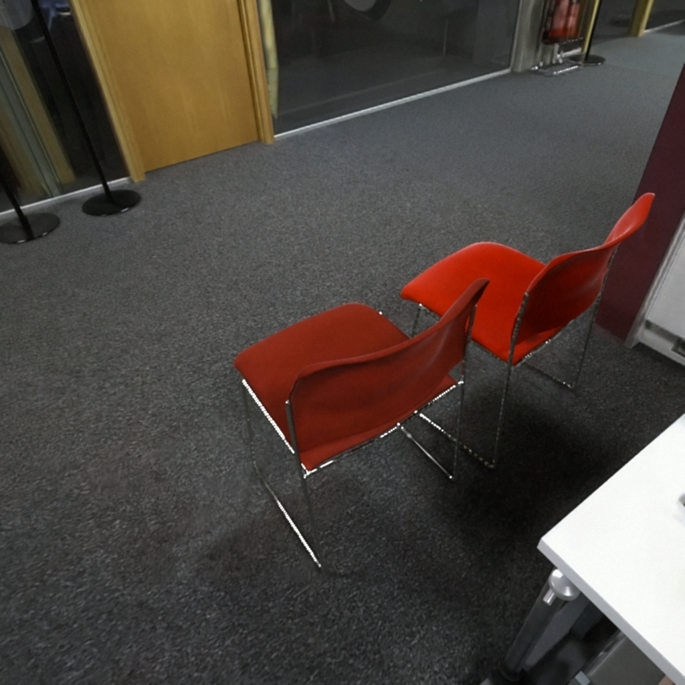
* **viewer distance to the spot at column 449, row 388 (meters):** 1.25
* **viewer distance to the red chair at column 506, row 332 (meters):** 1.37
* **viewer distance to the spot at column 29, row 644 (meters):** 1.24
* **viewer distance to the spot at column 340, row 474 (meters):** 1.56
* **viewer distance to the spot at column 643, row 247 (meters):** 1.68
